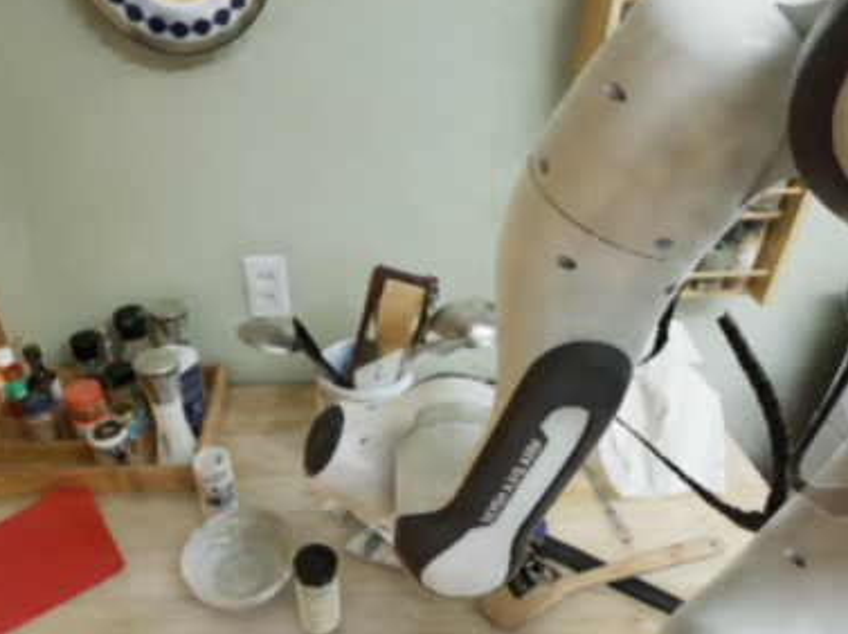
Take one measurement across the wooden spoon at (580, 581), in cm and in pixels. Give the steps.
True span ≈ 31.8 cm
Edges: (481, 615), (714, 537)
Span in pixels = √((714 - 481)² + (615 - 537)²) = 246 px
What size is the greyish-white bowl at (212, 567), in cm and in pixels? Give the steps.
True span ≈ 14.4 cm
Edges: (199, 597), (279, 517)
Span in pixels = √((279 - 199)² + (597 - 517)²) = 113 px
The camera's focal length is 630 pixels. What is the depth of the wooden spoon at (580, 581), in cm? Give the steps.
Distance = focal length × true span / span in pixels = 630 × 31.8 / 246 = 81.4 cm
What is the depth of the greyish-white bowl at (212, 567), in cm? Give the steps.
Distance = focal length × true span / span in pixels = 630 × 14.4 / 113 = 80.3 cm
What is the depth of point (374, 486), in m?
0.543
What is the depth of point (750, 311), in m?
1.085
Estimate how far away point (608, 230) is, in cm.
31.0
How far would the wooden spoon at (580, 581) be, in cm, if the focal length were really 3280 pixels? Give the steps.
Distance = focal length × true span / span in pixels = 3280 × 31.8 / 246 = 424.0 cm
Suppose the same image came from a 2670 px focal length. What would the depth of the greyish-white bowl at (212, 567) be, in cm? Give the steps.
Distance = focal length × true span / span in pixels = 2670 × 14.4 / 113 = 340.2 cm
